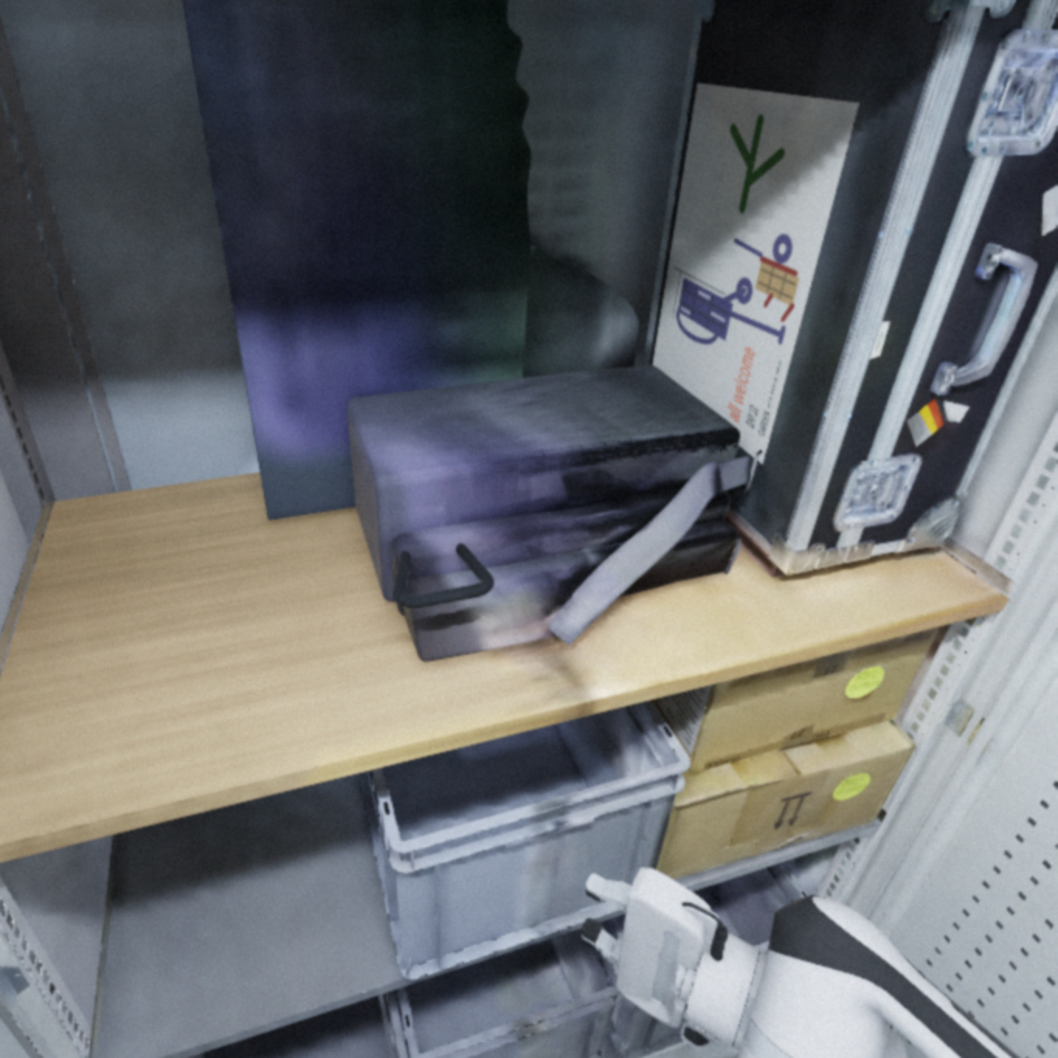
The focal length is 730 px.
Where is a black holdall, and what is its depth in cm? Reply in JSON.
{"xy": [554, 515], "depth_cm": 90.2}
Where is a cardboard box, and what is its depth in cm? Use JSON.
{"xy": [734, 813], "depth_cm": 107.3}
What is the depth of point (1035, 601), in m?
0.933
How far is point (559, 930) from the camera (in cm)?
105.1
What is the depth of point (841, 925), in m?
0.594
